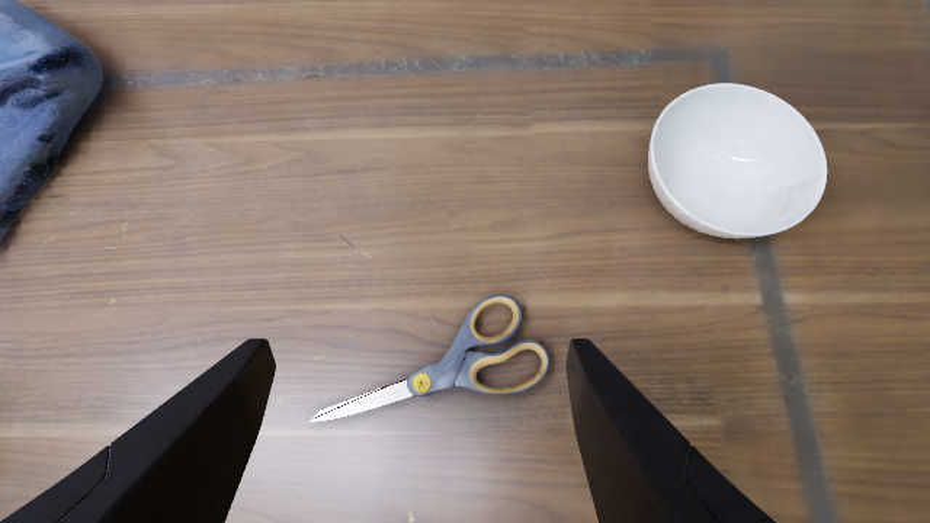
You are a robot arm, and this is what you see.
left or right of the jaws: the white bowl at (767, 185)
right
The surface at (477, 404) — left of the gripper or not? Write 1 for yes and 0 for no.
0
How deep is the white bowl relative to the fingertips, in the gripper's pointing direction?
29.5cm ahead.
What is the depth gap between the gripper fingertips and the surface at (313, 250), along the approach direction only?
About 27.8cm, forward only.
What's the along-axis gap between the gripper tips and the surface at (406, 237)?
28.6cm in the pointing direction.
How far in the gripper's pointing direction does the surface at (477, 404) lie beyond the fingertips?
16.8cm.
